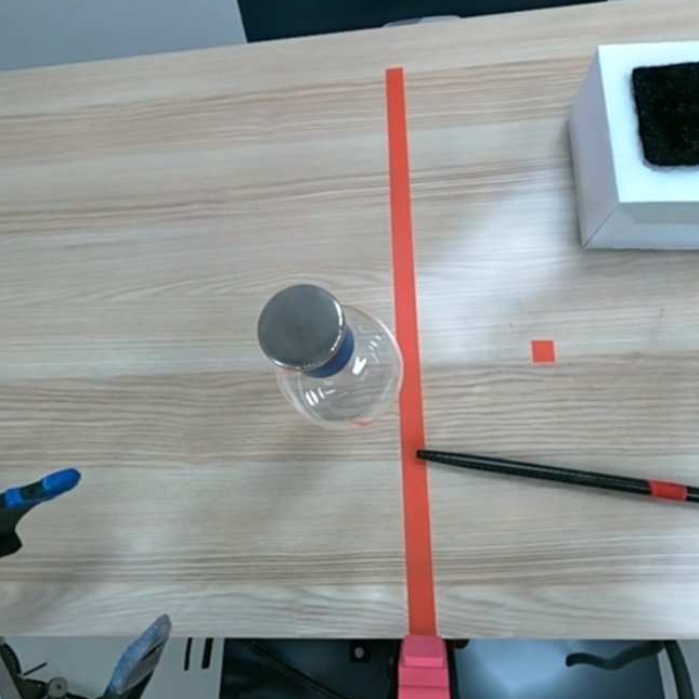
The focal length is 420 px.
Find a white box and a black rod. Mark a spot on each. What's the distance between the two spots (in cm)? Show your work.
White box: pixel (642, 205), depth ~ 31.5 cm
Black rod: pixel (547, 475), depth ~ 31.9 cm
Offset across the image ~ 21.6 cm
Depth offset = 31.9 - 31.5 = 0.4 cm
Straight-line distance = sqrt(offset across the image**2 + depth offset**2) = sqrt(21.6**2 + 0.4**2) = 21.6 cm
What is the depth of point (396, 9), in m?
0.546
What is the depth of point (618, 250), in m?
0.381
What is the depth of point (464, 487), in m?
0.332
